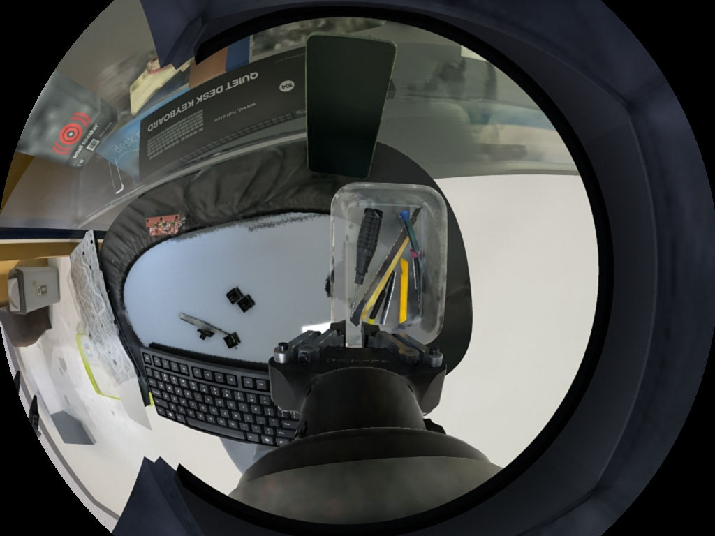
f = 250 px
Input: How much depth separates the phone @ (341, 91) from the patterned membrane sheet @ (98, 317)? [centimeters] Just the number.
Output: 8.6
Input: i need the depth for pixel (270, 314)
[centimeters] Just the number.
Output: 29.2
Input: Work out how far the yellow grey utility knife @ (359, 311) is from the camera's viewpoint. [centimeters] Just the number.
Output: 28.0
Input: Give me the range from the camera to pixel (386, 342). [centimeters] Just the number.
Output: 14.4
